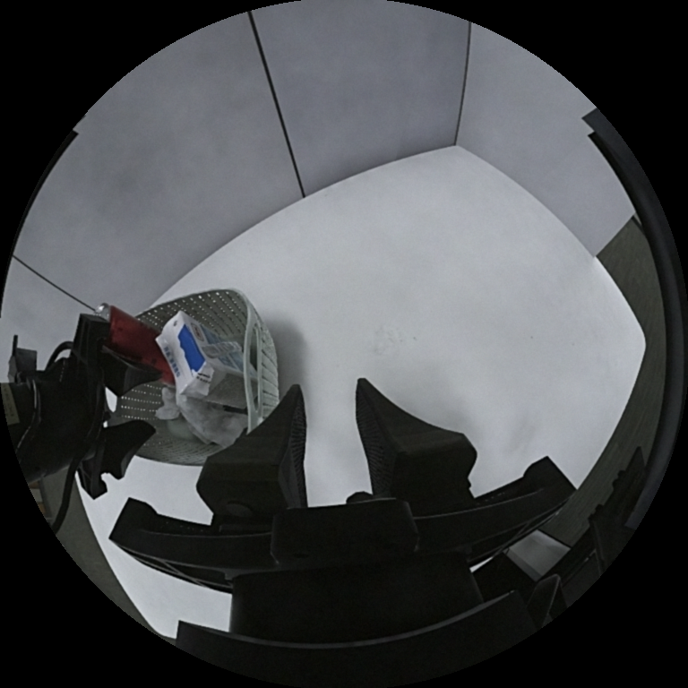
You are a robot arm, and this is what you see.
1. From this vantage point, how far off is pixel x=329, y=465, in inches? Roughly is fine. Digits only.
9
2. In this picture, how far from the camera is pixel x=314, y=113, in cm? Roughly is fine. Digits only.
22
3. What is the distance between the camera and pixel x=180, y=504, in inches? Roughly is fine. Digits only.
8
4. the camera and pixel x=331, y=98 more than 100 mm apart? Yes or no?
Yes.
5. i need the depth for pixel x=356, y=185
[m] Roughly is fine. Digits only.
0.34
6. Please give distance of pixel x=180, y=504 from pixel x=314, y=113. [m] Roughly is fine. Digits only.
0.56
